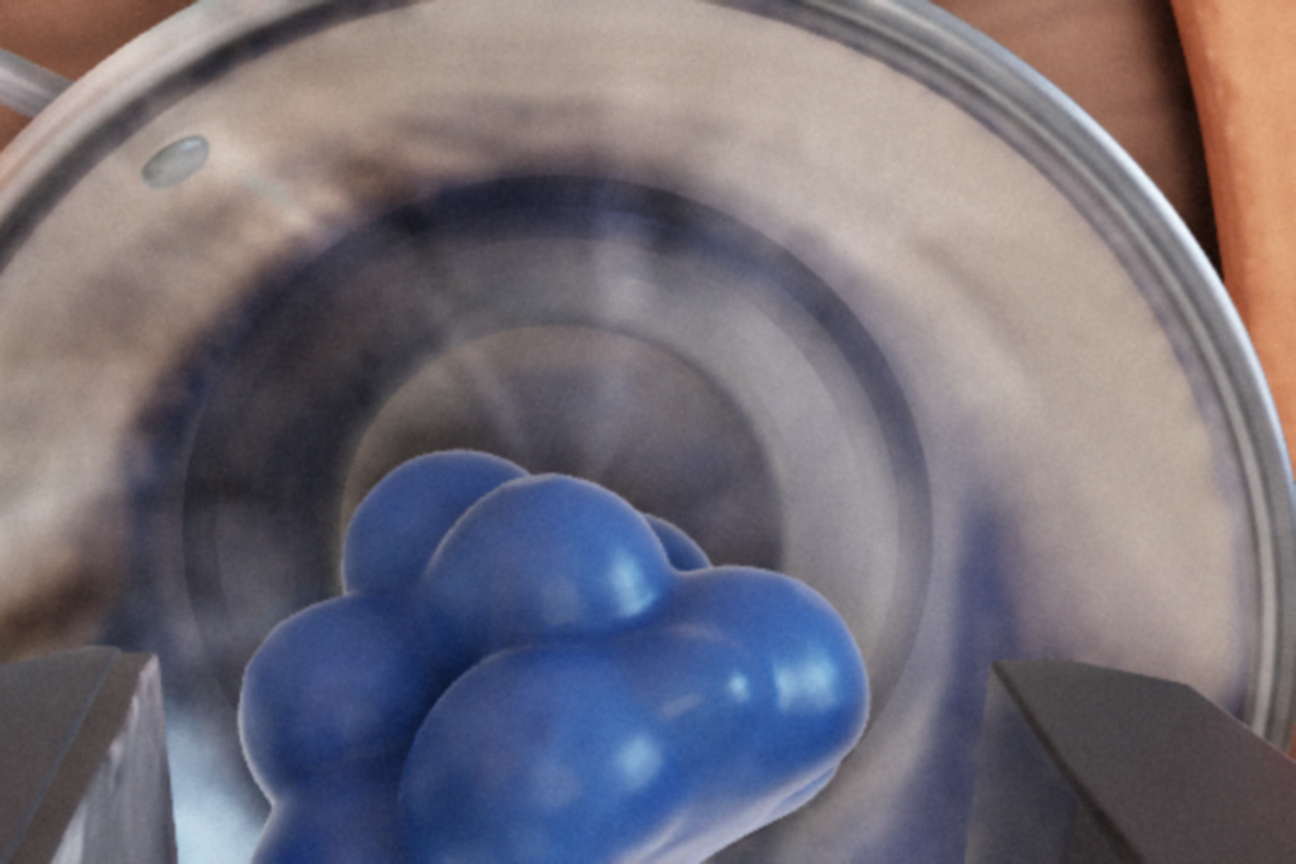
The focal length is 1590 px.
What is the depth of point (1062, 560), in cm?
12.0
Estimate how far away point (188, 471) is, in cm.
12.6
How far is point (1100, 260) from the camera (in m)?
0.10
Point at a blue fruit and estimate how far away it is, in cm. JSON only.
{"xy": [493, 649], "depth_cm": 10.2}
